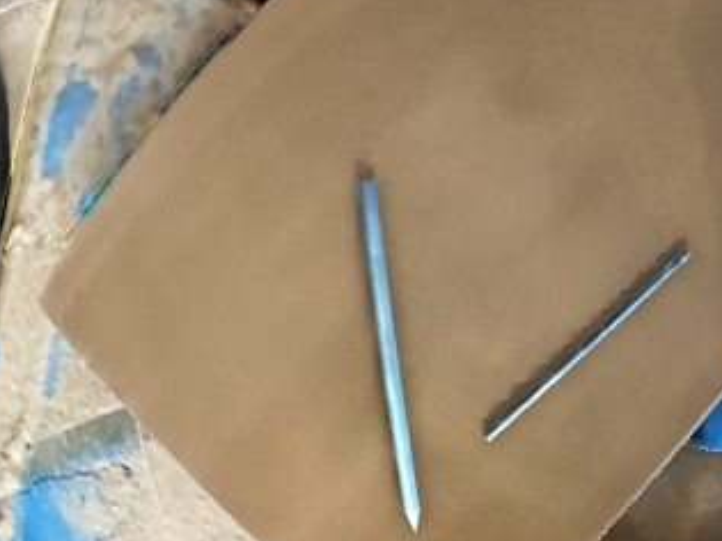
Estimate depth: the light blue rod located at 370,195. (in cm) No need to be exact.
about 28 centimeters
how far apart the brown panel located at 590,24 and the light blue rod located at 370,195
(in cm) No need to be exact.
about 13 centimeters
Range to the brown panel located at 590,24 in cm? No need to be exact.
about 28 centimeters
